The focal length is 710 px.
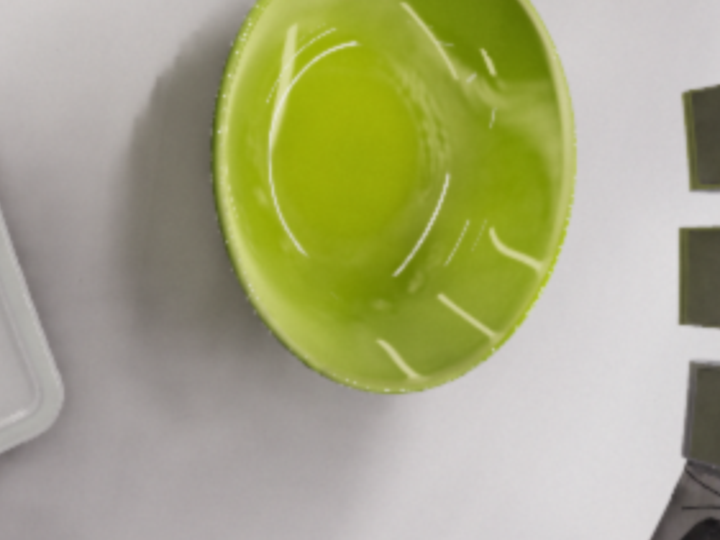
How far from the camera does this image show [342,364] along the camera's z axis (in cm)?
21.9

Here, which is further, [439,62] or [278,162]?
[439,62]

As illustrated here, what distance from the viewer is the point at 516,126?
27.1 cm

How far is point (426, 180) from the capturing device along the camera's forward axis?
27.6 centimetres

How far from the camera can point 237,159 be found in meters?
0.220

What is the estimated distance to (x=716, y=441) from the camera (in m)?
0.179

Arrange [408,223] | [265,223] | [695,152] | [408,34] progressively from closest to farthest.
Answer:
[695,152] < [265,223] < [408,34] < [408,223]

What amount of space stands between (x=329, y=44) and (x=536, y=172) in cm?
9.3

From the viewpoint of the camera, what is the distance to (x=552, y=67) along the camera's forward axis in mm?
254

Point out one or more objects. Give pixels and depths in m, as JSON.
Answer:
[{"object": "green bowl", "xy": [352, 234], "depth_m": 0.259}]

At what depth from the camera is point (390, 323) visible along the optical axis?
255mm

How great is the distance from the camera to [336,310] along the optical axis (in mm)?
247

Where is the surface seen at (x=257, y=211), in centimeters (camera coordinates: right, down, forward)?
(-3.3, -1.9, 23.0)

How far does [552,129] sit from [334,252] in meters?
0.096

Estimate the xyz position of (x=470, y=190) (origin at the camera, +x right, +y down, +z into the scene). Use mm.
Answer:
(44, -32, 281)

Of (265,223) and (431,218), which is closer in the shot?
(265,223)

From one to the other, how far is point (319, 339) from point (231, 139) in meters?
0.068
